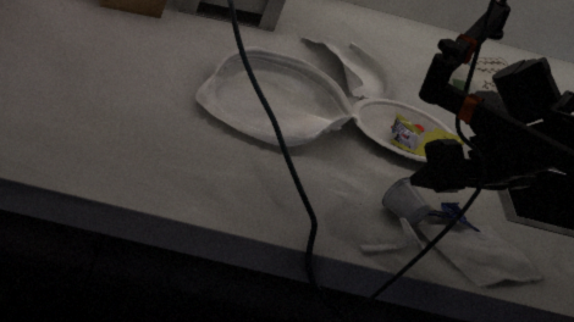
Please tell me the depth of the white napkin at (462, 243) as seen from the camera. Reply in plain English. I'd say 3.32 meters.
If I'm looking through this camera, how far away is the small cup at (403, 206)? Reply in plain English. Maybe 3.30 meters.
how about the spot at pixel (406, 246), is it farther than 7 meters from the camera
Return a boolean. false
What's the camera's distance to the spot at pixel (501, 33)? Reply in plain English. Looks like 3.19 meters.
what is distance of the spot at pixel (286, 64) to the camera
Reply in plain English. About 3.52 meters from the camera.
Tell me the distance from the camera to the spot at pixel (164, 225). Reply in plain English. It's roughly 3.13 meters from the lens.
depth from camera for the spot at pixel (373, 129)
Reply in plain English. I'd say 3.51 meters.
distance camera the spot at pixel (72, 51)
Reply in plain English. 3.42 meters or so.
